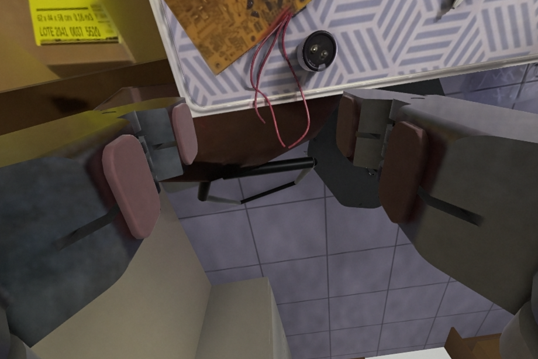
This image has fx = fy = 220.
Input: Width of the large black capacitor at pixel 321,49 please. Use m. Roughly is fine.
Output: 0.04 metres
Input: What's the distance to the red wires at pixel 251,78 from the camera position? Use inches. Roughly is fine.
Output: 10 inches
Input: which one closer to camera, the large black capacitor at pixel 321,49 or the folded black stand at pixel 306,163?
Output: the large black capacitor
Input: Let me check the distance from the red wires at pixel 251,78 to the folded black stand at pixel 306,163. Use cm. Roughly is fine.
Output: 35 centimetres
